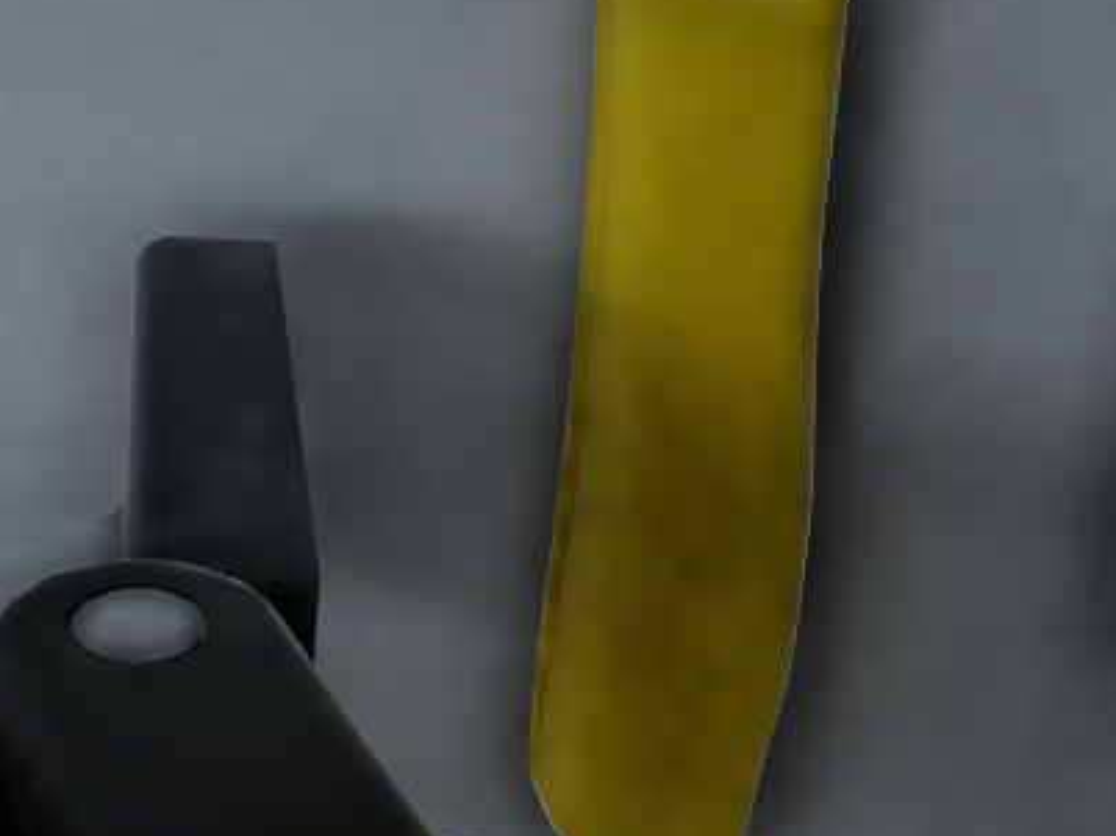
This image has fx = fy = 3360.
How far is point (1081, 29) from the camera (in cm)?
17.2
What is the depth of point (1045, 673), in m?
0.18
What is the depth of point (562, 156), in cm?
17.5
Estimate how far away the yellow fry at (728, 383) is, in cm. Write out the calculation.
Actual span ≈ 1.3 cm
Endpoints: (572, 370), (815, 391)
Span in pixels = √((815 − 572)² + (391 − 370)²) = 244 px
Depth = focal length × actual span / span in pixels = 3360 × 1.3 / 244 = 17.9 cm
